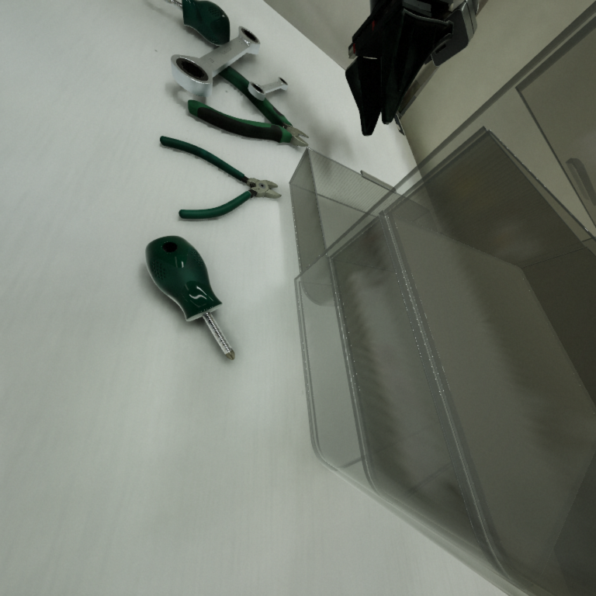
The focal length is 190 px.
* **estimated depth of the small silver ratchet wrench near 259,92 (m):** 0.249
* **estimated depth of the large silver ratchet wrench near 199,74 (m):** 0.210
* **estimated depth of the green handled cutting pliers near 284,126 (m):** 0.278
* **estimated depth of the green screwdriver near 177,267 (m):** 0.122
* **estimated depth of the point at 65,226 (m):** 0.130
